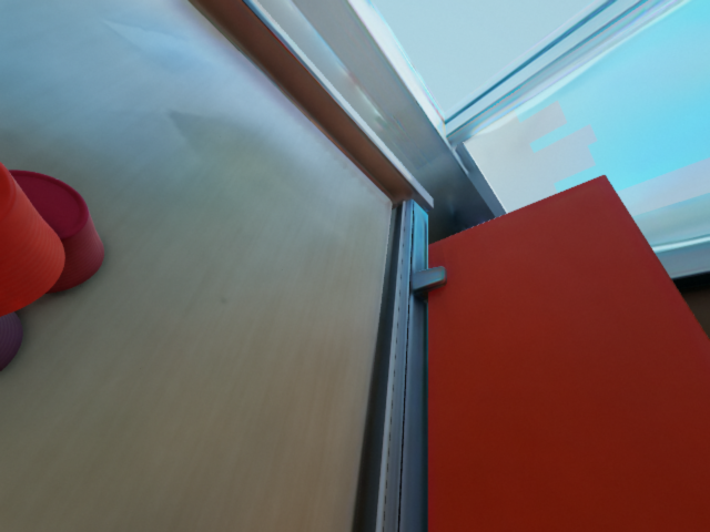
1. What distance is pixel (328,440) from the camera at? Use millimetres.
349
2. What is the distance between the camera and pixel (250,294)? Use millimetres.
336
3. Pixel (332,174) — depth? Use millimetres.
541
